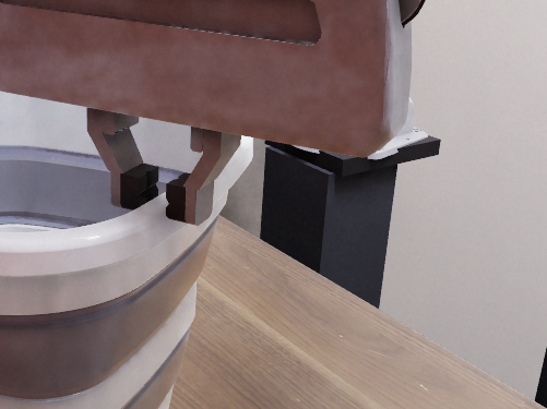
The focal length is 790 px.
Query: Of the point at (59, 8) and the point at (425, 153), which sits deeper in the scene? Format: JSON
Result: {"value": "point at (425, 153)"}
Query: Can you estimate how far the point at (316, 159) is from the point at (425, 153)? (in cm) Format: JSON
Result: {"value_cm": 17.9}
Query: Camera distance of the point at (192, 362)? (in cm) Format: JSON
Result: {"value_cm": 63.8}
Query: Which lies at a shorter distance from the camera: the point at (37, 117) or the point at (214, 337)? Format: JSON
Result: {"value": "point at (37, 117)"}
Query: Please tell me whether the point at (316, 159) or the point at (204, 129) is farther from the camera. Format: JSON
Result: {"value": "point at (316, 159)"}
